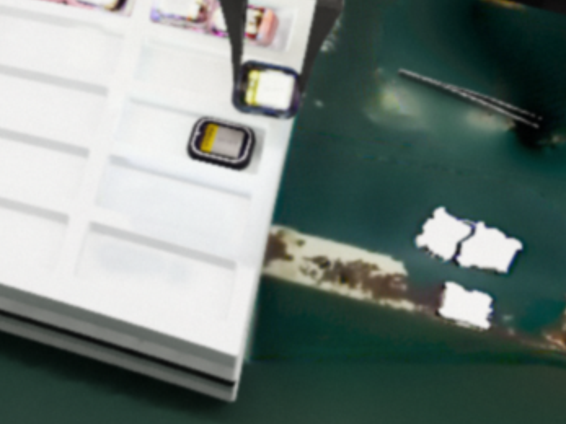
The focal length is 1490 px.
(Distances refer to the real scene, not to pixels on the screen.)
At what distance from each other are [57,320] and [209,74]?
23.7 centimetres

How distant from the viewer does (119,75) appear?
115.8cm

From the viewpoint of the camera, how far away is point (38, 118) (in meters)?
1.15

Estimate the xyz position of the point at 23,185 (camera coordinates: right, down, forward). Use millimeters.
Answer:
(-195, -20, 1115)

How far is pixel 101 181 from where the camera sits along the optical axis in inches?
43.87

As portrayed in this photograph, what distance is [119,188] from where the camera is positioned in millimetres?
1120

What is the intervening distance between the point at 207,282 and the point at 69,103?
190 millimetres

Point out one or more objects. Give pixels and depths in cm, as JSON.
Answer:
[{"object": "open black casing", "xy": [273, 80], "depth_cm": 110.7}]

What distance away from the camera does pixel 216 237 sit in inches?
43.51

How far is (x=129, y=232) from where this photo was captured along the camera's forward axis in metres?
1.09

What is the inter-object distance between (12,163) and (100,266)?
112 mm

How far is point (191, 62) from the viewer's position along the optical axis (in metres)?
1.19

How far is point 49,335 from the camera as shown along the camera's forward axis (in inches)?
43.24

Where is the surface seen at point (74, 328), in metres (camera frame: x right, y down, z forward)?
(-0.151, 0.084, 1.082)
